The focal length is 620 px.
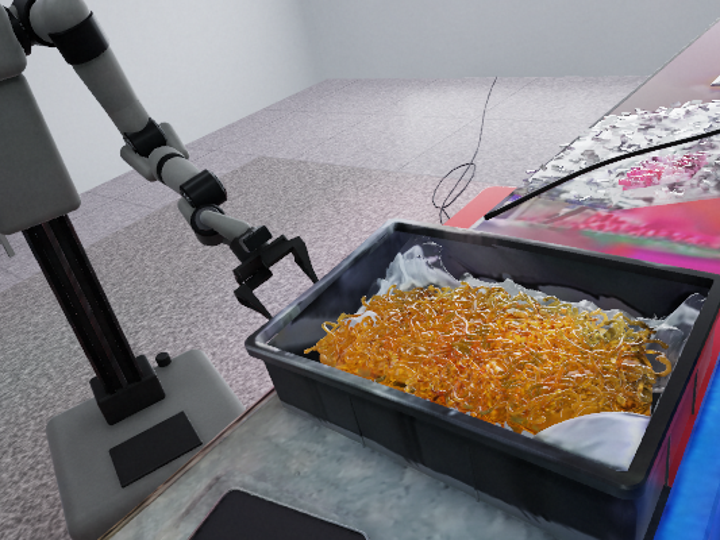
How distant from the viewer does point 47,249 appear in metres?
1.375

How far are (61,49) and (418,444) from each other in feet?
3.118

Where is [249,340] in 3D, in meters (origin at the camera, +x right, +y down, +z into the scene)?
(-0.121, 0.077, 0.675)

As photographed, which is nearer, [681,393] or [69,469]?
[681,393]

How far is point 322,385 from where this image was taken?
24.60 inches

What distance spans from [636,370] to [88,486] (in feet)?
4.203

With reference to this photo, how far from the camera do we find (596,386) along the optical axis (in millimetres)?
558

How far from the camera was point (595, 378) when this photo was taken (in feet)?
1.858

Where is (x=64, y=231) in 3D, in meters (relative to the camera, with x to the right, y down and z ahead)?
(-0.660, -0.086, 1.366)

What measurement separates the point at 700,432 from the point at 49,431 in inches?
64.83

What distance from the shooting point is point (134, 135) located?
1189 mm

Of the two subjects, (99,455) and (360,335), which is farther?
(99,455)

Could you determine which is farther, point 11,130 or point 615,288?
point 11,130

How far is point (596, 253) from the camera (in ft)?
2.257

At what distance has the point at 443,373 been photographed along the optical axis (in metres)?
0.611

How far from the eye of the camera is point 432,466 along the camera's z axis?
0.576 meters

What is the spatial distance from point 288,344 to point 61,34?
74.4 cm
